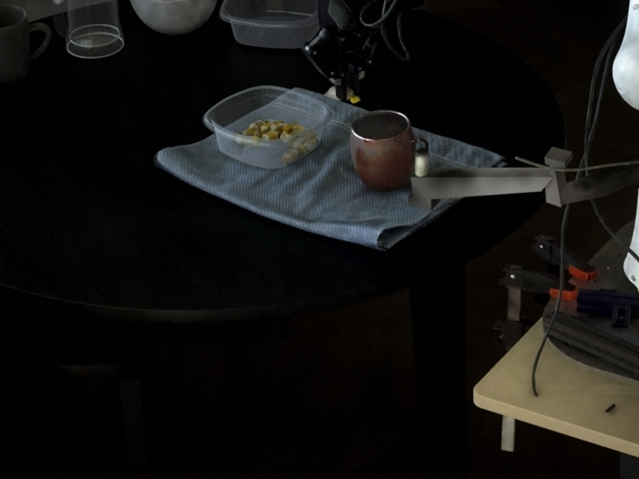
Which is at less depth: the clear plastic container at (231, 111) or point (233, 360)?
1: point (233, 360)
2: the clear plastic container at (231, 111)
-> 2: the clear plastic container at (231, 111)
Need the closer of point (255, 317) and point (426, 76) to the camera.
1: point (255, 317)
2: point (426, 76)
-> 1: point (255, 317)
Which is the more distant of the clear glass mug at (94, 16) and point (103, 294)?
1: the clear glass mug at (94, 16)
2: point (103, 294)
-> 1: the clear glass mug at (94, 16)
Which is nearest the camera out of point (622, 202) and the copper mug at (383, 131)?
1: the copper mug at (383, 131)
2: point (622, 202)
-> 1: the copper mug at (383, 131)
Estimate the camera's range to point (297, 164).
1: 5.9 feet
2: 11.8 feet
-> 2: 11.8 feet
